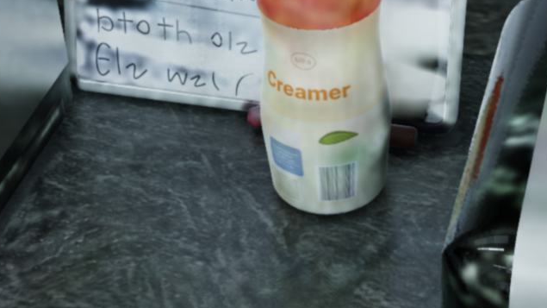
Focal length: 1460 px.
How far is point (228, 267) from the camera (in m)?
0.879
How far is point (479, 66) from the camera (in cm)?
103.3
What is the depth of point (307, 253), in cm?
88.5
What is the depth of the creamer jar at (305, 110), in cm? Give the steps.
Physical size: about 7.9 cm
Opposite edges: (260, 113), (390, 105)
Apparent size = sqrt((390 - 260)^2 + (113 - 105)^2) = 130 px
Depth = focal length * physical size / apparent size = 1460 * 7.9 / 130 = 88.7 cm
